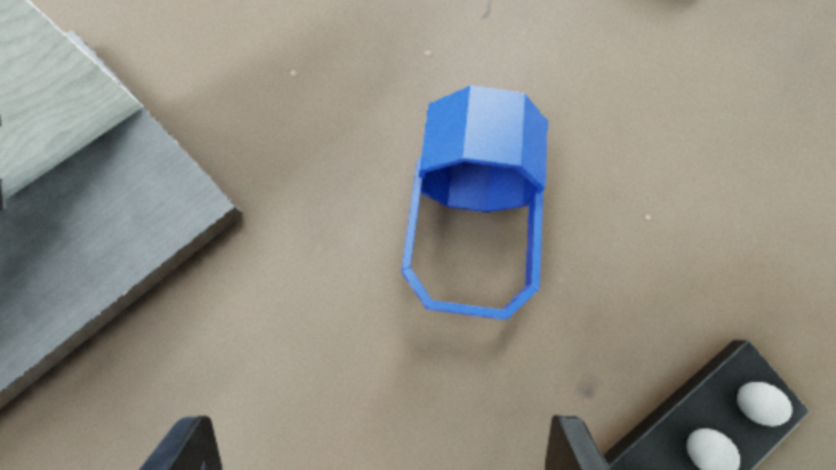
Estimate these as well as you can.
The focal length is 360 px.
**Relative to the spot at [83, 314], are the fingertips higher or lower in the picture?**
lower

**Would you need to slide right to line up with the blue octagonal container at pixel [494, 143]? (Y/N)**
Y

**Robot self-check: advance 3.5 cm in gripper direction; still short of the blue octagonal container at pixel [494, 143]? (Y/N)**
Y

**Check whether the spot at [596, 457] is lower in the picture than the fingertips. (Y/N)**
Y

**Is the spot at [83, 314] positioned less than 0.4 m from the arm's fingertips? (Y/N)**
Y

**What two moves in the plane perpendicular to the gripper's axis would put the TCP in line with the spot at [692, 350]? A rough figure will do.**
right by 16 cm / down by 5 cm

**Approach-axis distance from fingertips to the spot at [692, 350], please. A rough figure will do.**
9 cm

